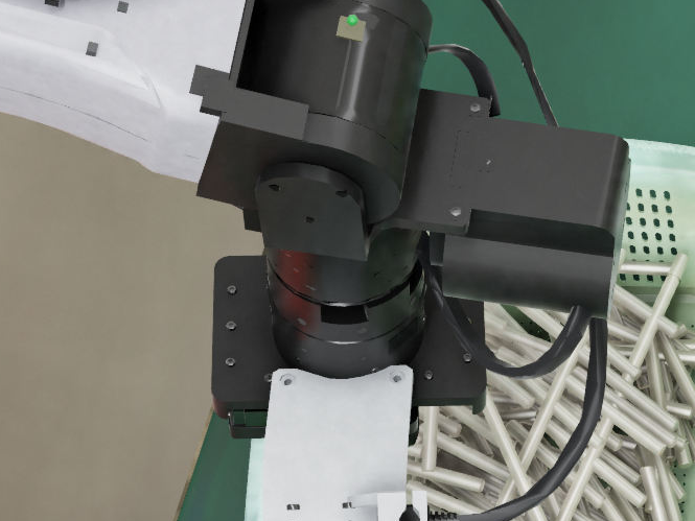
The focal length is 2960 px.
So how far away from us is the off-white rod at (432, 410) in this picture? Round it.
1.3 m
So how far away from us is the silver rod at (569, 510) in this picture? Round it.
1.3 m
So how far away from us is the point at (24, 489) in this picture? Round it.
2.1 m
